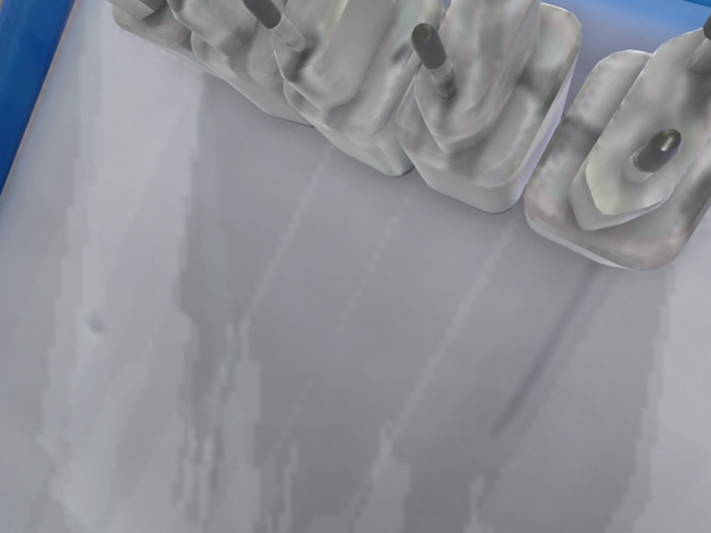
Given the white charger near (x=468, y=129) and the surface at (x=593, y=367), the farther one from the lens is the surface at (x=593, y=367).
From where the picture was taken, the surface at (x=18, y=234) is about 208 mm away.
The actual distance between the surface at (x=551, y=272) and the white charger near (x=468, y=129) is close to 65 mm.
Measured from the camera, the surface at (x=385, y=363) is 151 mm away.
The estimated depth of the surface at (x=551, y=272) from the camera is 134 mm.
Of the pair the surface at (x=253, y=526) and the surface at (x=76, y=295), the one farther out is the surface at (x=76, y=295).
